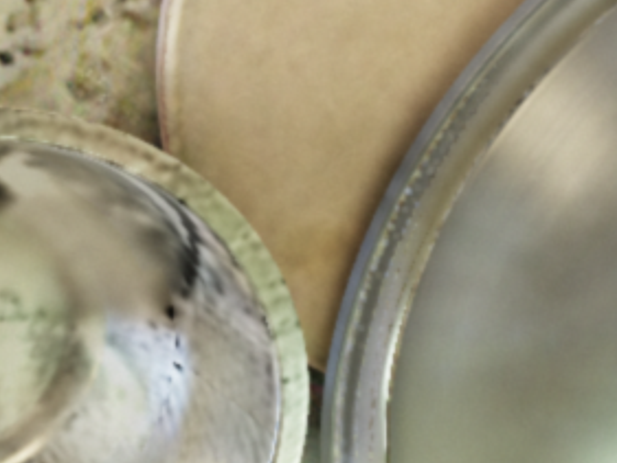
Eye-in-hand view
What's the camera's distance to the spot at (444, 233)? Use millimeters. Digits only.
358
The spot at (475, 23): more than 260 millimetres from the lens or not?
yes
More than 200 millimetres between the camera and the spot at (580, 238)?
yes
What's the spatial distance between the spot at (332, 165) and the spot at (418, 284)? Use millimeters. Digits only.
37
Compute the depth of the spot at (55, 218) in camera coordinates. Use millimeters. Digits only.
334
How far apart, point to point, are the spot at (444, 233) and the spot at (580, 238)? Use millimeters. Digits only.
30
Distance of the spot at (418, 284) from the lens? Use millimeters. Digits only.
362
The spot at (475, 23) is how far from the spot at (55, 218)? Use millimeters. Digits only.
100
